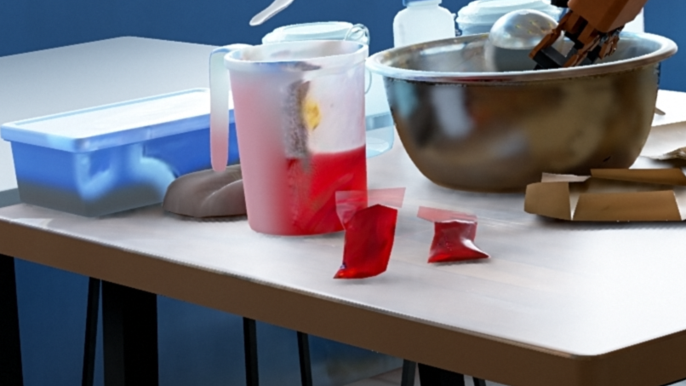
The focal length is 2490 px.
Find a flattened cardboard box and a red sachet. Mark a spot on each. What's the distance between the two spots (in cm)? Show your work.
Flattened cardboard box: pixel (612, 195), depth ~ 187.3 cm
Red sachet: pixel (375, 231), depth ~ 174.7 cm
Gap across the image ~ 18.0 cm
Depth gap = 187.3 - 174.7 = 12.6 cm
Straight-line distance = sqrt(gap across the image**2 + depth gap**2) = sqrt(18.0**2 + 12.6**2) = 22.0 cm
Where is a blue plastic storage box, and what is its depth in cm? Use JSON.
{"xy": [140, 175], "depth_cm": 203.9}
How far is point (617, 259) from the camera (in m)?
1.756
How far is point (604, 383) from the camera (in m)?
1.517
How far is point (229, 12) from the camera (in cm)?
355.8
